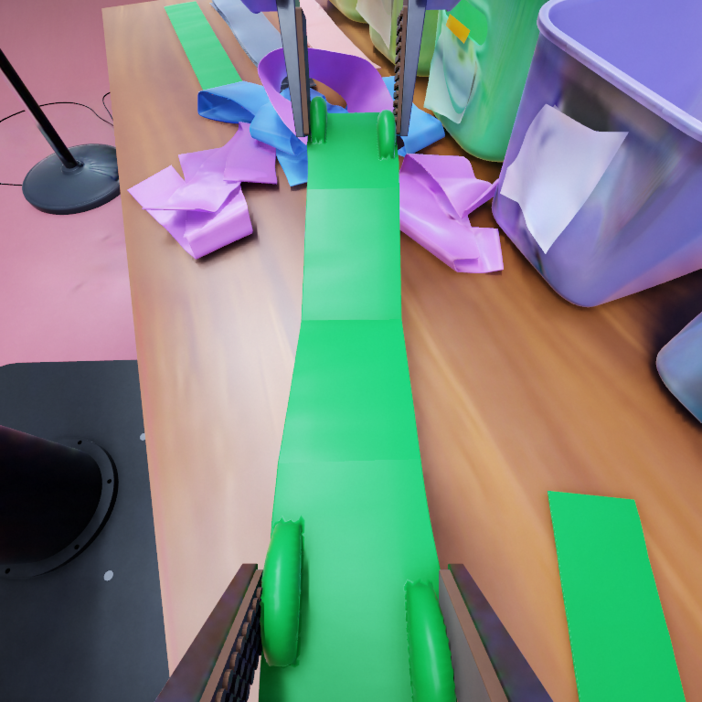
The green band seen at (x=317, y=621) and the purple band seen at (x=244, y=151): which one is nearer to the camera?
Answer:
green band
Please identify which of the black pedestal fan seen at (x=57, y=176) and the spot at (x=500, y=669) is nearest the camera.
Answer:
spot at (x=500, y=669)
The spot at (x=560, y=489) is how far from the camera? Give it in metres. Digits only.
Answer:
0.21
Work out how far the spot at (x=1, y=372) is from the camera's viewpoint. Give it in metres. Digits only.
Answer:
0.63
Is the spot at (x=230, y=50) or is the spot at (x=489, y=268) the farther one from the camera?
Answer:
spot at (x=230, y=50)
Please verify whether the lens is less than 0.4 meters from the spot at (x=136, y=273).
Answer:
yes
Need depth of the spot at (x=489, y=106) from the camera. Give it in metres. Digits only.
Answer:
0.31
